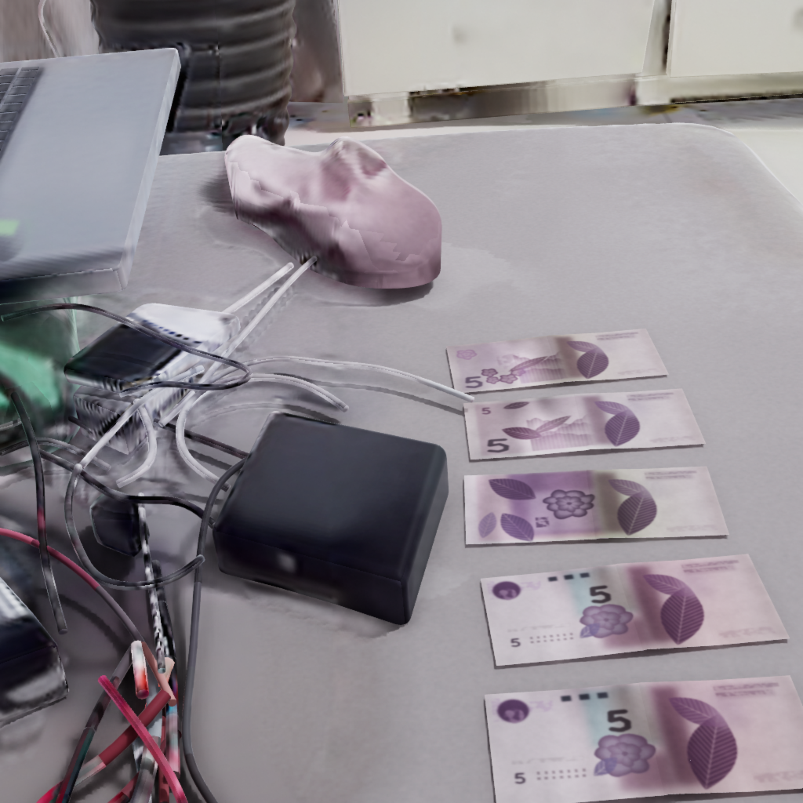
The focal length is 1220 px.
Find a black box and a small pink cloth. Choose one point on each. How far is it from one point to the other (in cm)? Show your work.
Black box: at (328, 485), depth ≈ 64.4 cm
Small pink cloth: at (374, 211), depth ≈ 88.8 cm
Gap across the image ≈ 18.3 cm
Depth gap = 88.8 − 64.4 = 24.4 cm
Distance = √(gap across the image² + depth gap²) = √(18.3² + 24.4²) = 30.5 cm
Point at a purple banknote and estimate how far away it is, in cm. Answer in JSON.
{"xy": [599, 739], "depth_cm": 51.9}
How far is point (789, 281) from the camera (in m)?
0.880
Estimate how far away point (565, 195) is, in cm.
104.6
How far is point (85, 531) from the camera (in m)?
0.676
